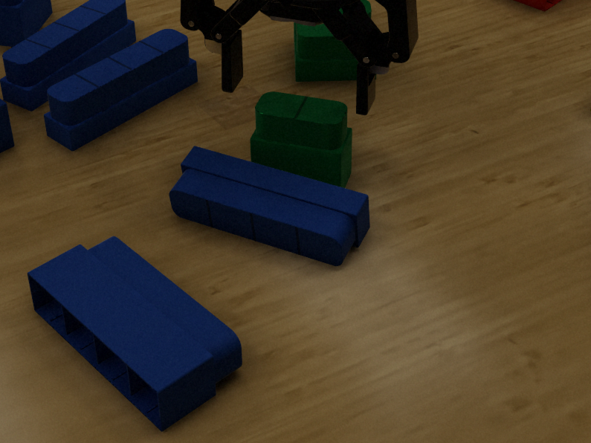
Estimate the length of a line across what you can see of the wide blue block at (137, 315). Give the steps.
Real size ≈ 6.5 cm
Endpoints: (91, 364), (171, 281)
Apparent size = √((171 − 91)² + (364 − 281)²) = 115 px
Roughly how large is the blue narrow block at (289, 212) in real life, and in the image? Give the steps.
Real size ≈ 12.6 cm
Endpoints: (177, 181), (365, 234)
Apparent size = √((365 − 177)² + (234 − 181)²) = 195 px
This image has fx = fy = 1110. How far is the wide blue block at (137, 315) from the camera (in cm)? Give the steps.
Distance = focal length × real size / apparent size = 1110 × 6.5 / 115 = 62.7 cm
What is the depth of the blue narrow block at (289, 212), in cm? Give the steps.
Distance = focal length × real size / apparent size = 1110 × 12.6 / 195 = 71.7 cm
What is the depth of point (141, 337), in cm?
60.3
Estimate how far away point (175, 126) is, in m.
0.824
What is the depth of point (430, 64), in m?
0.882
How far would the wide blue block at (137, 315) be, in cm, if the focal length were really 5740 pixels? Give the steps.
Distance = focal length × real size / apparent size = 5740 × 6.5 / 115 = 324.4 cm
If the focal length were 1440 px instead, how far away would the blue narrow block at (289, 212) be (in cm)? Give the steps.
Distance = focal length × real size / apparent size = 1440 × 12.6 / 195 = 93.0 cm
